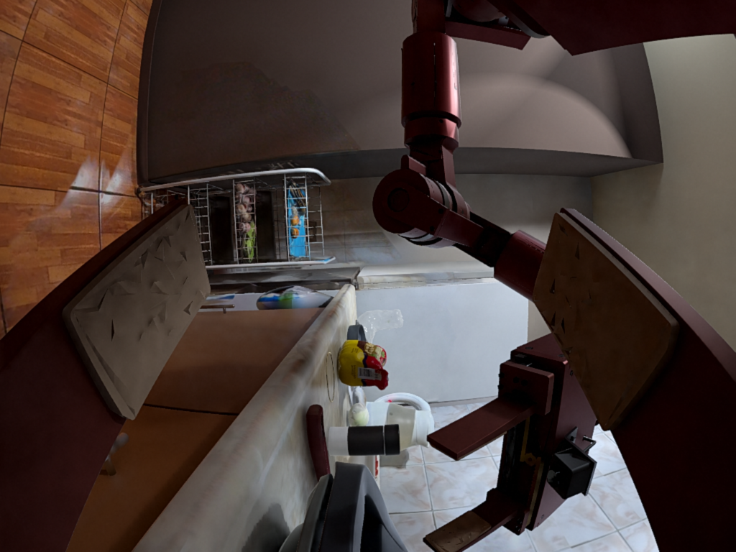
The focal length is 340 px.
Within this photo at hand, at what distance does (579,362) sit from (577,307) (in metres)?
0.010

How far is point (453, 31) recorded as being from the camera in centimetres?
38.7

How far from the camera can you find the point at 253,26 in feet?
3.509

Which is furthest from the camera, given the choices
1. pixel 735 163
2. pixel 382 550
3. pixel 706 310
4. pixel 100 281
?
pixel 706 310

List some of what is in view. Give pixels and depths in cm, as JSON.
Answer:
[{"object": "wire rack", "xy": [212, 228], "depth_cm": 141.1}, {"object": "spatula", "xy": [318, 454], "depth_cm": 36.1}, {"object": "spice jar", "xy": [359, 445], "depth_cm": 47.1}, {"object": "long pale slab", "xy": [412, 271], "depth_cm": 129.8}]

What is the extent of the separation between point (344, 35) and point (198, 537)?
1405 millimetres

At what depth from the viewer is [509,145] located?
1.132 metres

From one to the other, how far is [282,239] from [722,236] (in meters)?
2.122

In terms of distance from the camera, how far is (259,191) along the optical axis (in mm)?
1410

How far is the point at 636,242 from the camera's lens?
4.562 ft

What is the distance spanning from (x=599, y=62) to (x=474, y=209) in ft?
3.399

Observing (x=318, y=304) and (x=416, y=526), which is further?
(x=318, y=304)

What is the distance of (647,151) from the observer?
1.096 m

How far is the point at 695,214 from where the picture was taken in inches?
37.48

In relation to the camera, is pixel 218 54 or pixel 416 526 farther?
pixel 218 54

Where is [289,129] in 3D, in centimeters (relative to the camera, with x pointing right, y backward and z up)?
(-28.5, -114.9, 53.2)

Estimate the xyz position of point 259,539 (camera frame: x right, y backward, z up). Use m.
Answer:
(-0.078, -0.188, -0.189)

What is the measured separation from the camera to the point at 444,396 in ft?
4.090
